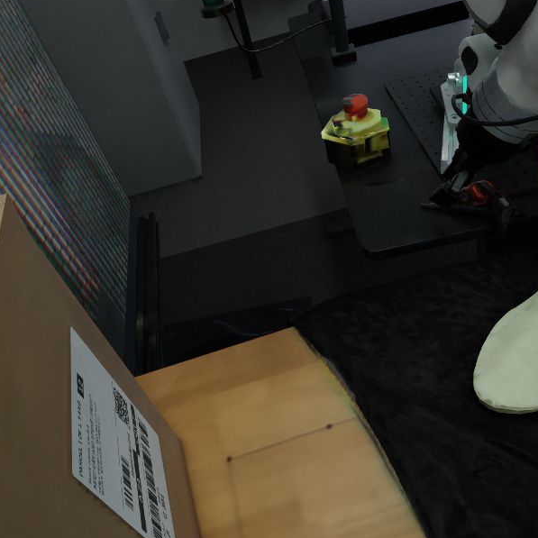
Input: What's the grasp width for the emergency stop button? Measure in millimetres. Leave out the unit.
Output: 116
